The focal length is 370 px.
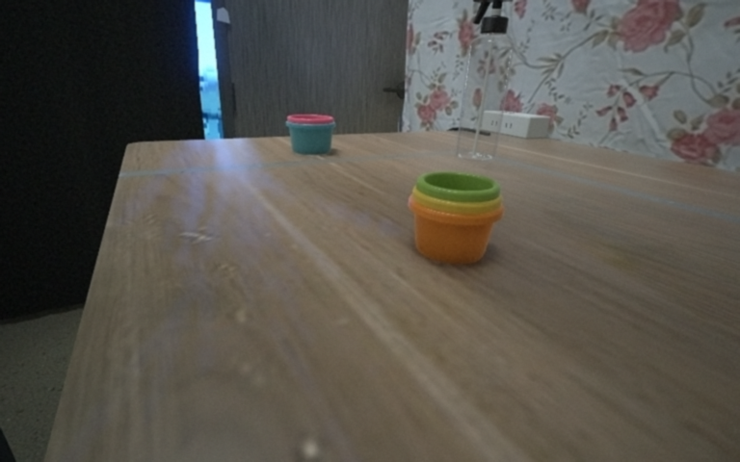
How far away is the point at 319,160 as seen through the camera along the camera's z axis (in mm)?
468

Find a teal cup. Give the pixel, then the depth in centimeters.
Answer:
(318,143), 49.3 centimeters

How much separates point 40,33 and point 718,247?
187.3cm

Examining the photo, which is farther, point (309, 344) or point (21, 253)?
point (21, 253)

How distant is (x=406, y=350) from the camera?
0.480 feet

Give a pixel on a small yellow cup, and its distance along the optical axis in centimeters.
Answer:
(423, 201), 20.9 centimeters

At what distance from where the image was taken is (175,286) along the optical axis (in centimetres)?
18.3

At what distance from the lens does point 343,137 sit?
653 millimetres

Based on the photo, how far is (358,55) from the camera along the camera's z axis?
1914 mm

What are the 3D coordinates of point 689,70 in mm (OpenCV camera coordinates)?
(458, -230, 535)

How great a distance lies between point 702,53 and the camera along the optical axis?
52.0 cm

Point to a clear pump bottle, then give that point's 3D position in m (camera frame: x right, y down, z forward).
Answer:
(487, 65), at (0.140, -0.197, 0.445)

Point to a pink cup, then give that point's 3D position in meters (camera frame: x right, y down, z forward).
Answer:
[310,120], at (-0.076, -0.141, 0.476)

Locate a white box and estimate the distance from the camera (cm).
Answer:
[521,129], 72.0 cm

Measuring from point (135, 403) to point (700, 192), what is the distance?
0.512 meters

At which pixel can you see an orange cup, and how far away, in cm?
(460,236), 20.7 cm

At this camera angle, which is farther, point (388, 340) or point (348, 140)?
point (348, 140)

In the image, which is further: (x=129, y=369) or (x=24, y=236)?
(x=24, y=236)

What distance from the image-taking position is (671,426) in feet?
0.387

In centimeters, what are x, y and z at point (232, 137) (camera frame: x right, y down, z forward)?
(-64.2, -44.0, 174.7)

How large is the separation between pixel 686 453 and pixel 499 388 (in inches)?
2.08

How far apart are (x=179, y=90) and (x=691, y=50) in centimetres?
165.0

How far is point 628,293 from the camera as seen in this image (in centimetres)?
19.4
